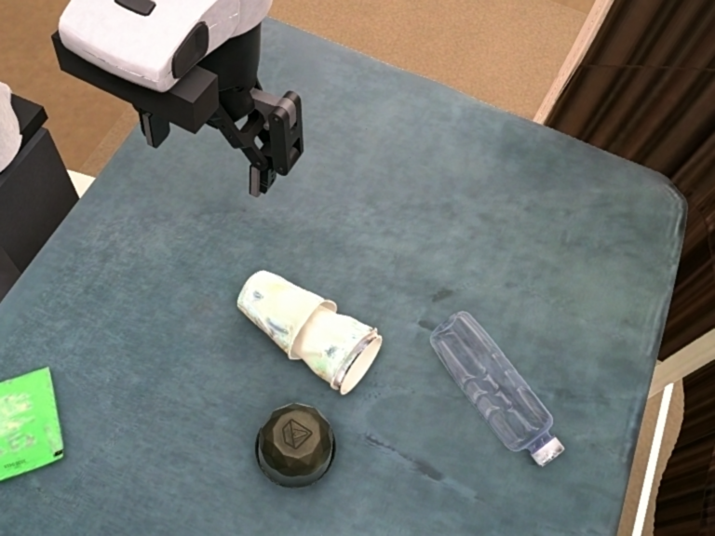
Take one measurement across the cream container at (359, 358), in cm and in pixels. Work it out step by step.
True size ≈ 7.2 cm
Endpoints: (338, 390), (376, 334)
Apparent size = √((376 − 338)² + (390 − 334)²) = 68 px
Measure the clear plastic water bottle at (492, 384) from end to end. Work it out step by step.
True size ≈ 16.3 cm
Endpoints: (443, 321), (541, 447)
Apparent size = √((541 − 443)² + (447 − 321)²) = 160 px
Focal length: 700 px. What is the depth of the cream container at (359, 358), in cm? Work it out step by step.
Depth = focal length × true size / apparent size = 700 × 7.2 / 68 = 74.1 cm
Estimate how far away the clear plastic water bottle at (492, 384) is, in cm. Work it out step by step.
Depth = focal length × true size / apparent size = 700 × 16.3 / 160 = 71.3 cm
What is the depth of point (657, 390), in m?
1.446
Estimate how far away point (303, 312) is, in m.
0.727
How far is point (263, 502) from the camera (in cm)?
70.5
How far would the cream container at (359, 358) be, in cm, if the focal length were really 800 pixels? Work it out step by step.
Depth = focal length × true size / apparent size = 800 × 7.2 / 68 = 84.7 cm
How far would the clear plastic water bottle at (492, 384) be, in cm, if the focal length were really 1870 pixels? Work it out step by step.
Depth = focal length × true size / apparent size = 1870 × 16.3 / 160 = 190.5 cm
